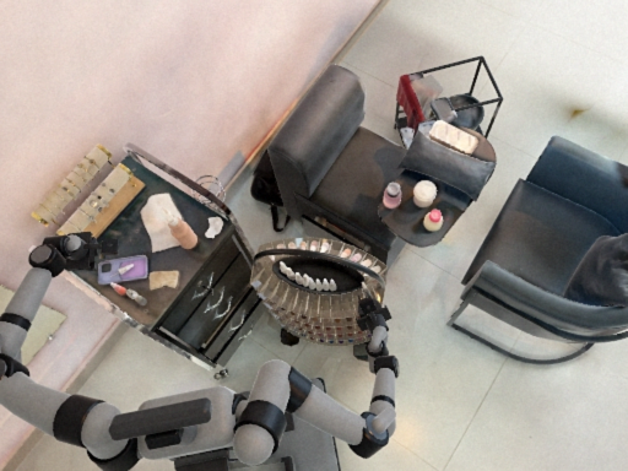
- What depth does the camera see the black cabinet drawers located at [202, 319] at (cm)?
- Approximately 190 centimeters.
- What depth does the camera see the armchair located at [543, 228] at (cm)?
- Approximately 207 centimeters.
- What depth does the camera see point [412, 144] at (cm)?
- Approximately 198 centimeters.
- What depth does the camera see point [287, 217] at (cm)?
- Approximately 265 centimeters.
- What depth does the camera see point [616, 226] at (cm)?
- Approximately 205 centimeters.
